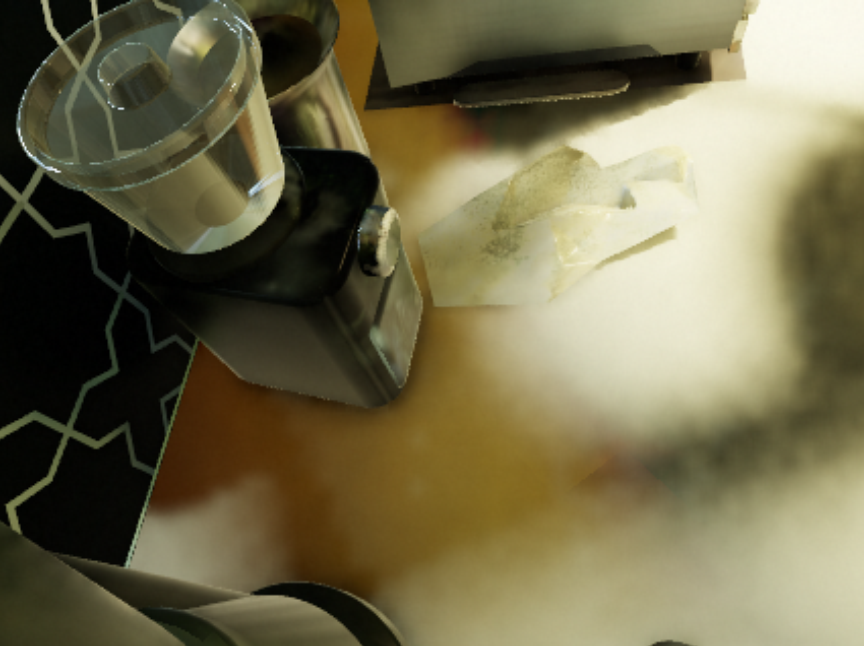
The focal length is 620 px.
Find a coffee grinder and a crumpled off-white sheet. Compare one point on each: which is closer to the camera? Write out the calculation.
Coffee grinder: at (244, 228), depth: about 33.7 cm
Crumpled off-white sheet: at (505, 244), depth: about 49.6 cm
Compare the depths: 33.7 < 49.6
Closer to the camera: coffee grinder
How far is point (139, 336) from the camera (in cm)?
47.1
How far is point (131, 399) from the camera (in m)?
0.464
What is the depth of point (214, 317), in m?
0.395
